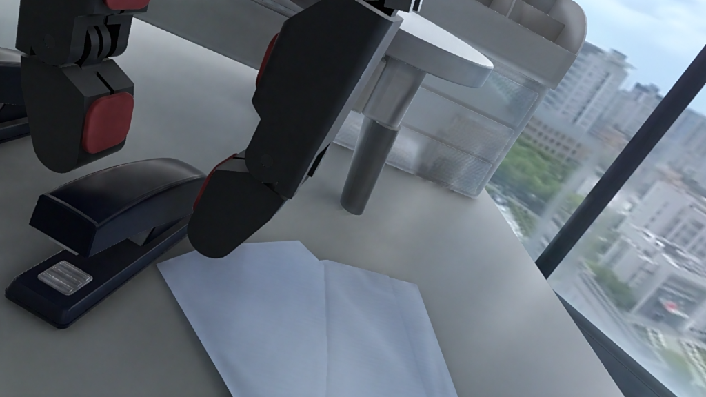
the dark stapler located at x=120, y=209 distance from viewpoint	8.3 inches.
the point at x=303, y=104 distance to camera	8.2 inches.
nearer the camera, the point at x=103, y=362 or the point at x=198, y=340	The point at x=103, y=362.
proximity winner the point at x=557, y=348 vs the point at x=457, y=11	The point at x=557, y=348.
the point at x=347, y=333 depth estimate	11.4 inches.
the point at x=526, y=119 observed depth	21.7 inches.
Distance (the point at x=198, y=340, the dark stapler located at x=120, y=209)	2.9 inches.
